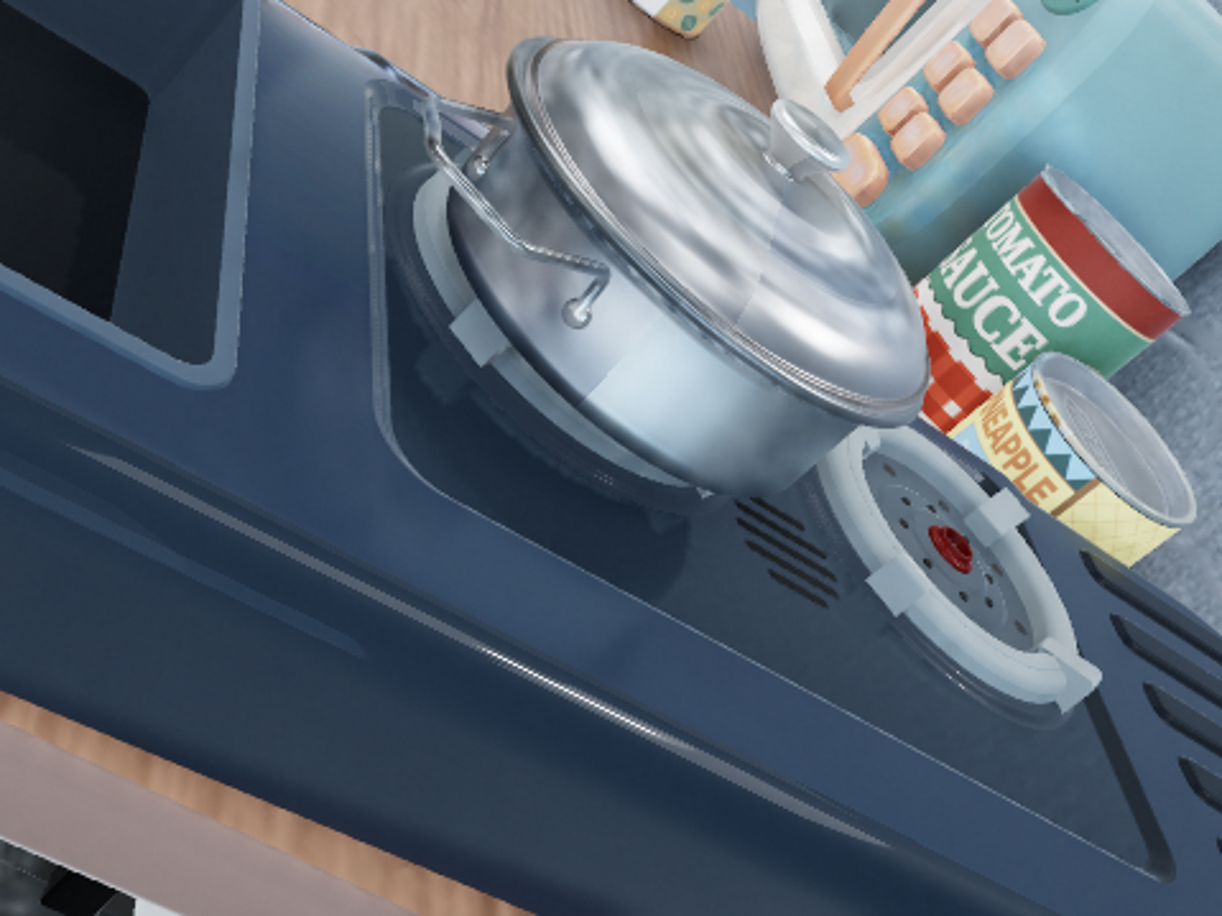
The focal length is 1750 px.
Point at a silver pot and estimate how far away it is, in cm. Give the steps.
Location: (674, 422)
Edge pixels: (434, 94), (811, 466)
Apparent size = sqrt((811 - 434)^2 + (466 - 94)^2) = 530 px
Physical size ≈ 9.2 cm
Distance from the camera = focal length * physical size / apparent size = 1750 * 9.2 / 530 = 30.4 cm
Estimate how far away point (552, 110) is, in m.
0.30
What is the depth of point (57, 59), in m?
0.34
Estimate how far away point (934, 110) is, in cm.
61.7
